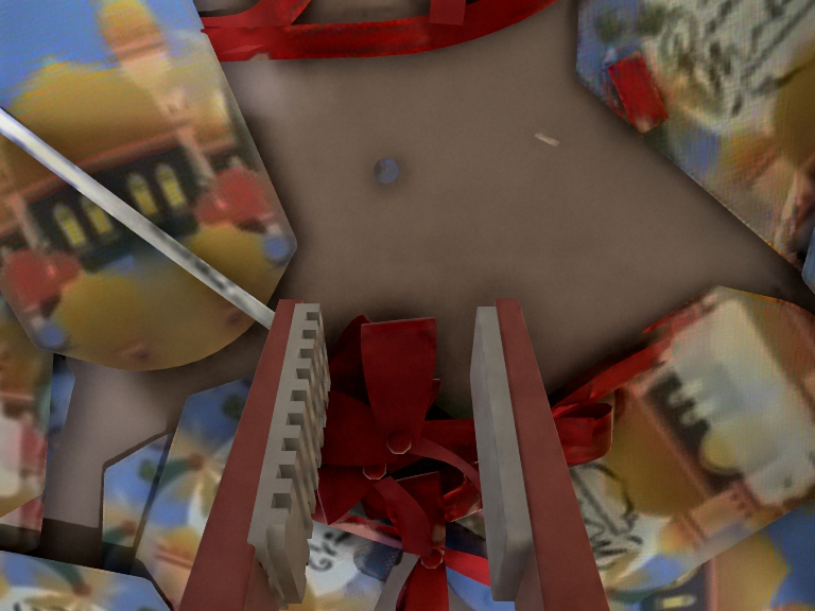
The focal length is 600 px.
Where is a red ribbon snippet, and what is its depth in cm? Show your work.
Position in the image: (623, 73)
Opposite edges: (622, 59), (653, 127)
Apparent size = √((653 - 622)² + (127 - 59)²) = 75 px
True size ≈ 1.4 cm
Distance from the camera = focal length × true size / apparent size = 600 × 1.4 / 75 = 11.2 cm
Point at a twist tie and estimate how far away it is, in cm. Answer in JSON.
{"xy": [161, 243], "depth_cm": 11.7}
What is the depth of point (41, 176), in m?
0.114
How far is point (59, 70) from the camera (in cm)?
11.0
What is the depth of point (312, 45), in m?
0.113
